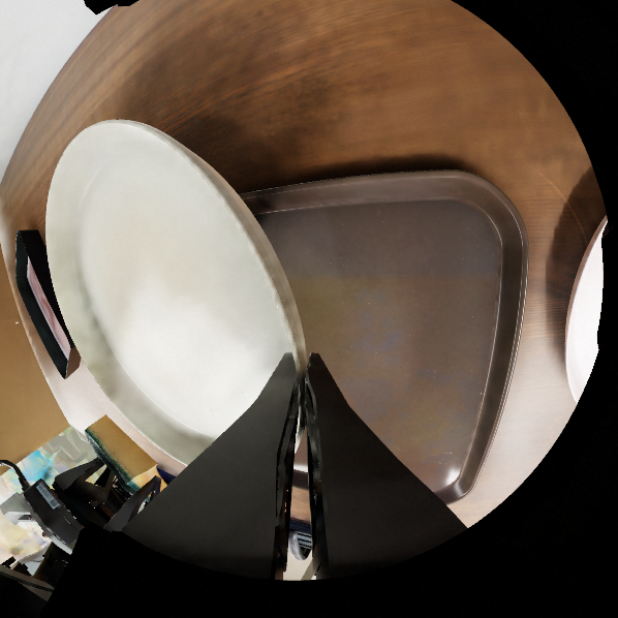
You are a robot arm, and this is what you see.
[request] I need to know: is the spot at (297,515) over 30 in from the camera? Write 1 for yes and 0 for no.
[reply] 0
[request] Need depth of the spot at (582,364) from the camera. No need to be exact.
[reply] 6 in.
[request] Give me the range from the camera to the spot at (42,109). No need to be exact.
[reply] 11 in.
[request] Compute the depth of the spot at (475,354) in camera coordinates. No need to be exact.
[reply] 7 in.
